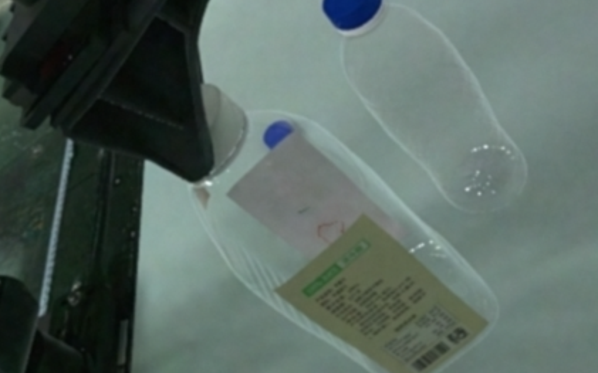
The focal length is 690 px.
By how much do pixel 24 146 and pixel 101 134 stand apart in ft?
2.468

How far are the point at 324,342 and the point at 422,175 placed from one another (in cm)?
15.1

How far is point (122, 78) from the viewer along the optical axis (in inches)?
9.73

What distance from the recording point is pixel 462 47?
2.034 feet

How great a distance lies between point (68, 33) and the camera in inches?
9.57

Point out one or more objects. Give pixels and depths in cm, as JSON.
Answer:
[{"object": "large clear bottle", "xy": [394, 268], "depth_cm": 34.6}, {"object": "clear bottle without label", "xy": [422, 94], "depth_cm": 41.3}]

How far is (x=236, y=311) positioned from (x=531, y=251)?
0.230 meters

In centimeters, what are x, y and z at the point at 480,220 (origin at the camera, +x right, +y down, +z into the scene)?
(12.2, 2.2, 52.4)

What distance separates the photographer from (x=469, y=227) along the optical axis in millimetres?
525

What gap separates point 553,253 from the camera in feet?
1.599

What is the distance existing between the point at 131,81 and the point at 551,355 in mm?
322

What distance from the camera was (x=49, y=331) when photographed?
2.129ft

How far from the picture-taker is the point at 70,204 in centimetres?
79.4

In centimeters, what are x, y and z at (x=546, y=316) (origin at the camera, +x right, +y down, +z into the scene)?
(14.6, 7.8, 46.8)

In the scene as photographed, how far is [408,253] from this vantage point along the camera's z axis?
0.346m
